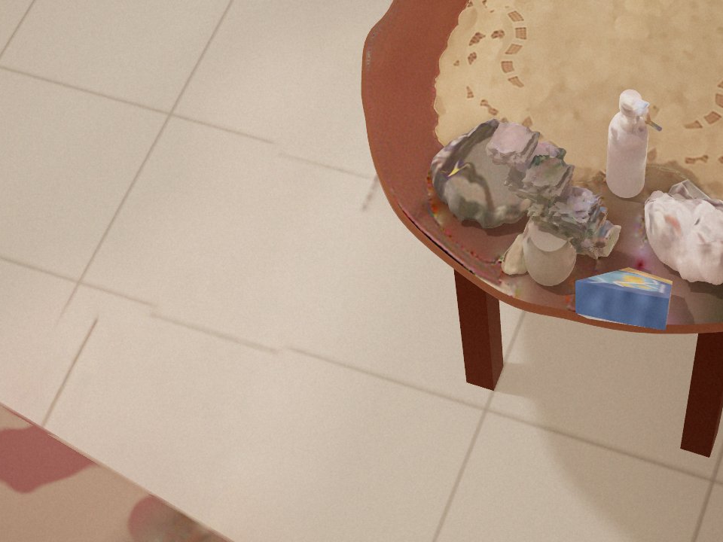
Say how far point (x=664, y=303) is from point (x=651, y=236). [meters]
0.15 meters

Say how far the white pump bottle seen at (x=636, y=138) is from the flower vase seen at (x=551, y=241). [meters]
0.15 meters

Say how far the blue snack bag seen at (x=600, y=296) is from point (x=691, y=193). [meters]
0.24 meters

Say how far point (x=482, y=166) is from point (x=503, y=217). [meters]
0.07 meters

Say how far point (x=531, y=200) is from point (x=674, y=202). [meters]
0.16 meters

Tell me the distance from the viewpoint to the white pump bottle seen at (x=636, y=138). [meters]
1.80 meters

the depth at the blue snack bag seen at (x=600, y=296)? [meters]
1.71 meters

